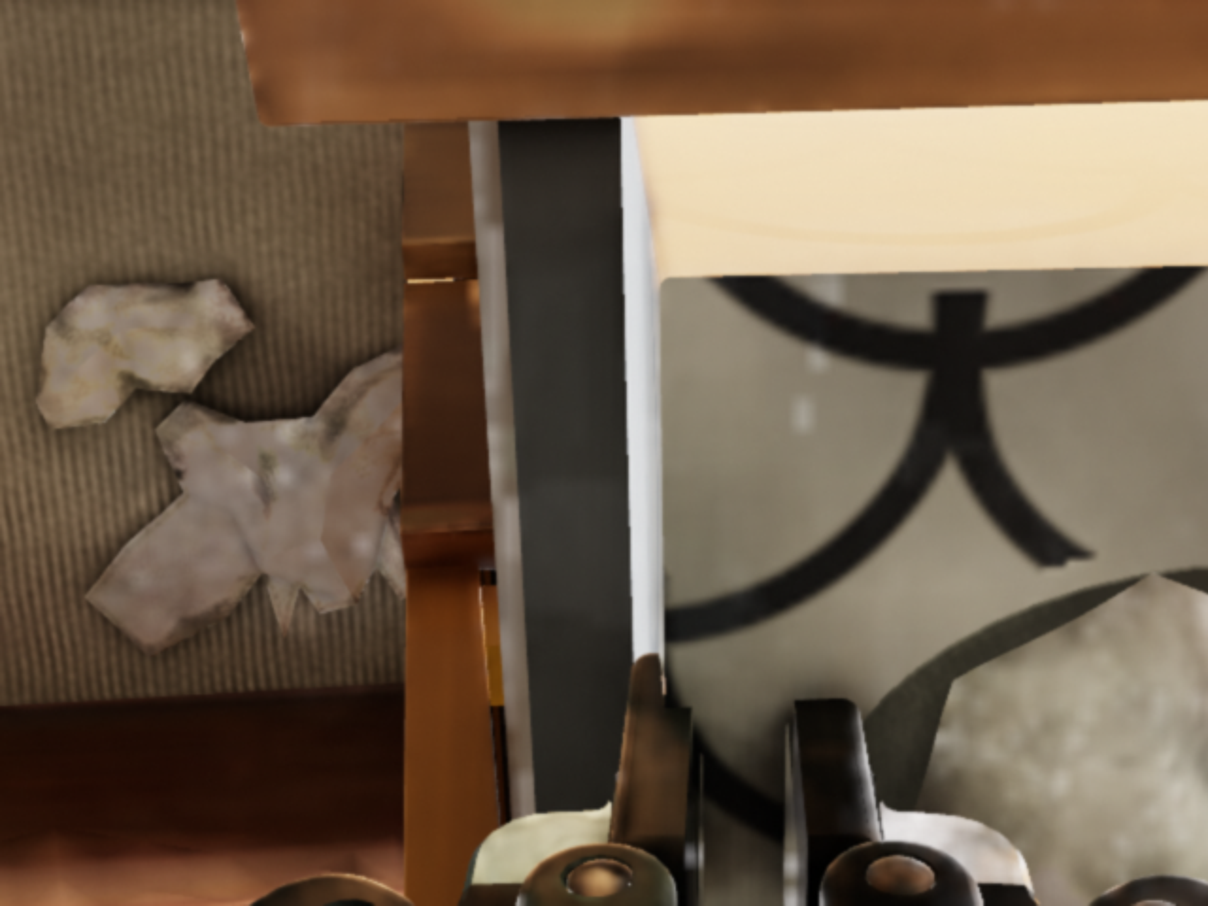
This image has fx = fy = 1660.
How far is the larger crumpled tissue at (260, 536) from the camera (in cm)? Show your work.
Actual size ≈ 12.5 cm
Opposite edges: (229, 417), (286, 635)
Size in pixels = √((286 - 229)² + (635 - 417)²) = 225 px
Depth = focal length · actual size / size in pixels = 1660 · 12.5 / 225 = 92.2 cm
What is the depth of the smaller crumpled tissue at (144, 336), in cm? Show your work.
Actual size ≈ 10.9 cm
Opposite edges: (39, 373), (239, 304)
Size in pixels = √((239 - 39)² + (373 - 304)²) = 212 px
Depth = focal length · actual size / size in pixels = 1660 · 10.9 / 212 = 85.3 cm
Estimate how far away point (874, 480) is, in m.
0.15
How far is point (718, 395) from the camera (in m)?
0.14
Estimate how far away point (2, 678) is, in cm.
96.2
